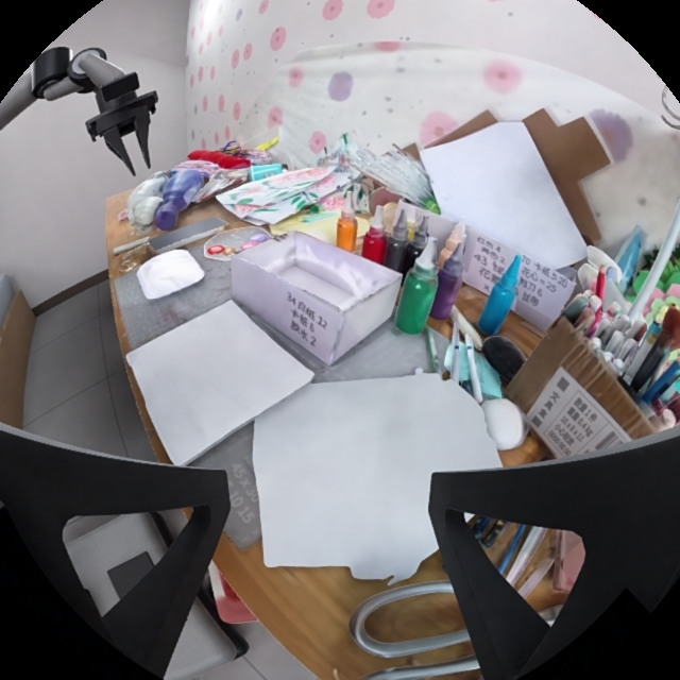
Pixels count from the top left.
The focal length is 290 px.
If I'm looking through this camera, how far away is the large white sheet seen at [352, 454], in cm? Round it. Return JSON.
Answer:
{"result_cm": 21}
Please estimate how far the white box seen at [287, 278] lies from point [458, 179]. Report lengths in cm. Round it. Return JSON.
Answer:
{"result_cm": 32}
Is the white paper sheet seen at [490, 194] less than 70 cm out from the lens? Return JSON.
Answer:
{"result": true}
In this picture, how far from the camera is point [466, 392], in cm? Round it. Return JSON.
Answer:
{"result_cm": 24}
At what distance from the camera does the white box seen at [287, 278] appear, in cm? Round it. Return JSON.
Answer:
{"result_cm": 37}
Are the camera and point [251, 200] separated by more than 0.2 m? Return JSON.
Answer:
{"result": true}
